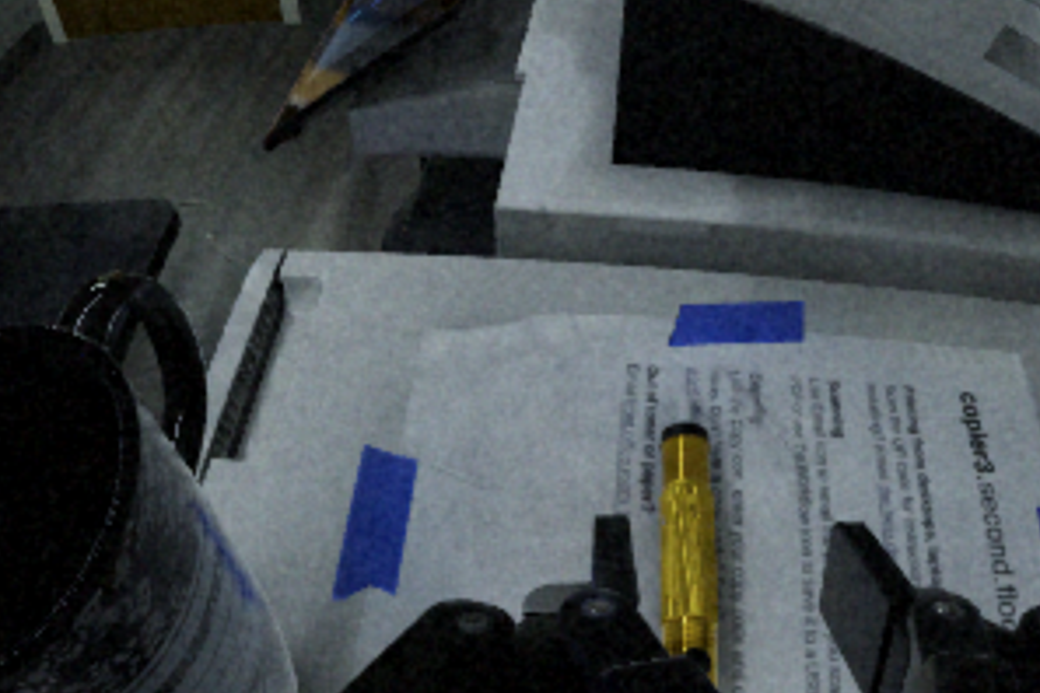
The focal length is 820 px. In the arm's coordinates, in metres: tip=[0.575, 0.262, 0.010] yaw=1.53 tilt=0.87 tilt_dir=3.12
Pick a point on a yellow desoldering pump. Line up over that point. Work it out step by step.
Yellow desoldering pump: at (698, 561)
Going straight down, the gripper lands at: (670, 684)
Error right in the image ≈ 0.009 m
Error up in the image ≈ 0.042 m
Image right, in the arm's axes = (cos(yaw), sin(yaw)) = (cos(1.53), sin(1.53)) = (0.041, 0.999)
Image up, in the arm's axes = (-sin(yaw), cos(yaw)) = (-0.999, 0.041)
Move = error right * image right + error up * image up = 0.009 * (0.041, 0.999) + 0.042 * (-0.999, 0.041) = (-0.042, 0.011) m
Goal = tip + move = (0.575, 0.262) + (-0.042, 0.011) = (0.533, 0.273) m
Length of the move = sqrt((-0.042)^2 + 0.011^2) = 0.043 m
Lined up to begin with (within 0.02 m)? 0.043 >= 0.02, so no
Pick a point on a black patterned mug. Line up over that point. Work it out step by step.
Black patterned mug: at (54, 596)
Going straight down, the gripper lands at: (670, 684)
Error right in the image ≈ -0.192 m
Error up in the image ≈ -0.005 m, ignoring height (the point only appears above the landing spot because of the viewpoint)
Image right, in the arm's axes = (cos(yaw), sin(yaw)) = (cos(1.53), sin(1.53)) = (0.041, 0.999)
Image up, in the arm's axes = (-sin(yaw), cos(yaw)) = (-0.999, 0.041)
Move = error right * image right + error up * image up = -0.192 * (0.041, 0.999) + (-0.005) * (-0.999, 0.041) = (-0.003, -0.192) m
Goal = tip + move = (0.575, 0.262) + (-0.003, -0.192) = (0.572, 0.070) m
Length of the move = sqrt((-0.003)^2 + (-0.192)^2) = 0.192 m
Lined up to begin with (within 0.02 m)? 0.192 >= 0.02, so no
